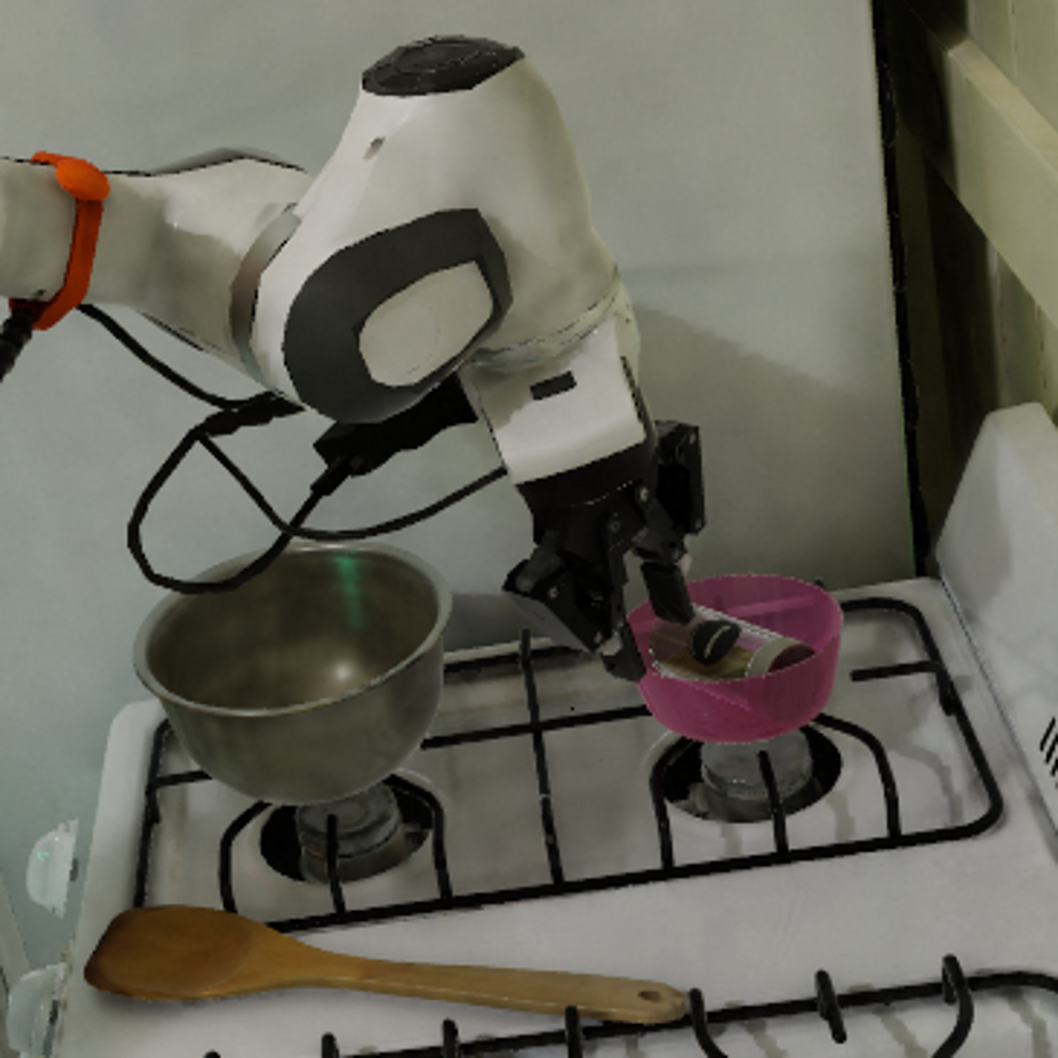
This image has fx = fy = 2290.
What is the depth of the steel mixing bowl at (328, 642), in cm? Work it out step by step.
Real size: about 16.1 cm
Edge pixels: (174, 730), (451, 615)
Apparent size = sqrt((451 - 174)^2 + (730 - 615)^2) = 300 px
Distance from the camera = focal length * real size / apparent size = 2290 * 16.1 / 300 = 122.9 cm
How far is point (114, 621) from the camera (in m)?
1.48
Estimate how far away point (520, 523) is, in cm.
143.2
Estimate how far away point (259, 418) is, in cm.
110.2
